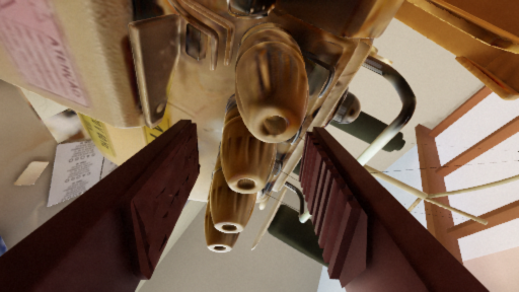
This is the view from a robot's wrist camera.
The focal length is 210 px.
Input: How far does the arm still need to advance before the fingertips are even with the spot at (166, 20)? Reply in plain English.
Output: 1.9 cm along the approach axis.
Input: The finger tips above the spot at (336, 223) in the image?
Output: Yes.
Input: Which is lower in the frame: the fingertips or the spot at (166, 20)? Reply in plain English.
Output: The fingertips are lower in the frame.
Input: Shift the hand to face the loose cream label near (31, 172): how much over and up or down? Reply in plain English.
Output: 20.0 cm left and 6.6 cm down in the tool frame.
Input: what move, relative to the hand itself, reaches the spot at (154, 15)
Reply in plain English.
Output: Looks like 4.1 cm left, 4.8 cm up and 3.3 cm forward.
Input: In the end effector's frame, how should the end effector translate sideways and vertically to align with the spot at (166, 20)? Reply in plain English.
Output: The alignment correction needed for the spot at (166, 20) in the tool frame is 3.1 cm left and 4.5 cm up.
